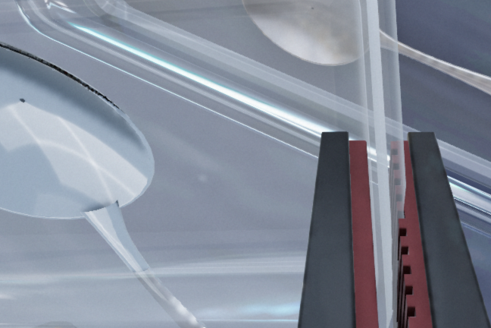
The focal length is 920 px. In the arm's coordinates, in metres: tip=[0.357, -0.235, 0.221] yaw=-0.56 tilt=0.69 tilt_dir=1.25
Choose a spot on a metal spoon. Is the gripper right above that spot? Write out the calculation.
Metal spoon: pixel (7, 149)
Going straight down, the gripper lands at: (440, 196)
Error right in the image ~ -0.070 m
Error up in the image ~ 0.008 m
Image right, in the arm's axes = (cos(yaw), sin(yaw)) = (cos(-0.56), sin(-0.56)) = (0.847, -0.531)
Image up, in the arm's axes = (-sin(yaw), cos(yaw)) = (0.531, 0.847)
Move = error right * image right + error up * image up = -0.070 * (0.847, -0.531) + 0.008 * (0.531, 0.847) = (-0.055, 0.044) m
Goal = tip + move = (0.357, -0.235) + (-0.055, 0.044) = (0.302, -0.191) m
Distance to move = sqrt((-0.055)**2 + 0.044**2) = 0.070 m
Lined up (within 0.02 m)? 0.070 >= 0.02, so no
